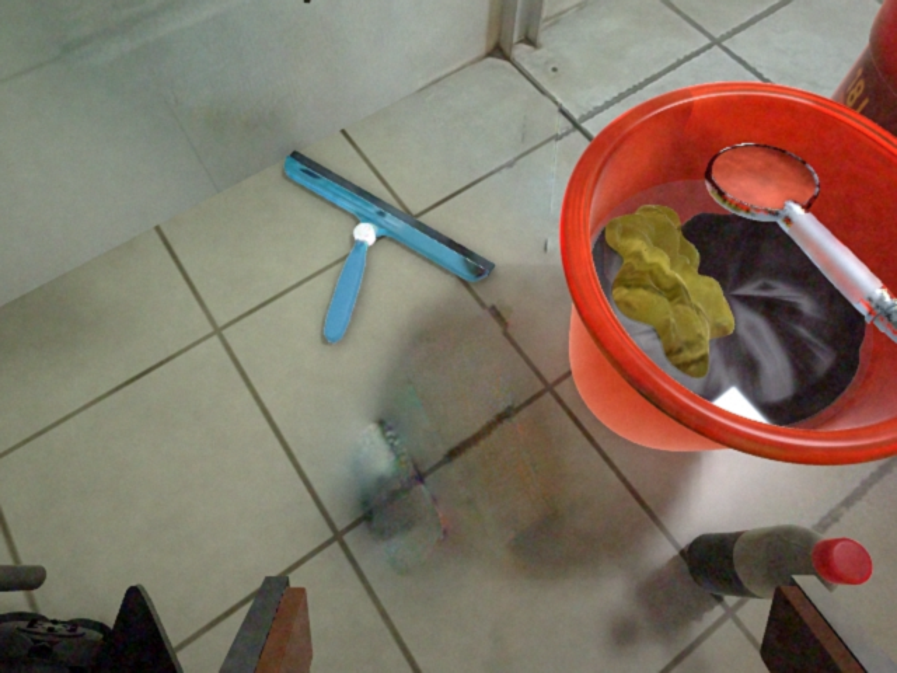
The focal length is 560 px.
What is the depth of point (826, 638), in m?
0.078
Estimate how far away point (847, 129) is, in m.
0.481
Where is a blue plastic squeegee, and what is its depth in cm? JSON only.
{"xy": [374, 218], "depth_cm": 75.7}
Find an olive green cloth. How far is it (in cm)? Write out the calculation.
Location: (688, 303)
Endpoints: (620, 216), (709, 363)
Apparent size = sqrt((709 - 620)**2 + (363 - 216)**2) = 172 px
Physical size ~ 16.0 cm
Distance = focal length * physical size / apparent size = 560 * 16.0 / 172 = 52.1 cm
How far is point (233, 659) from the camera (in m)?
0.075
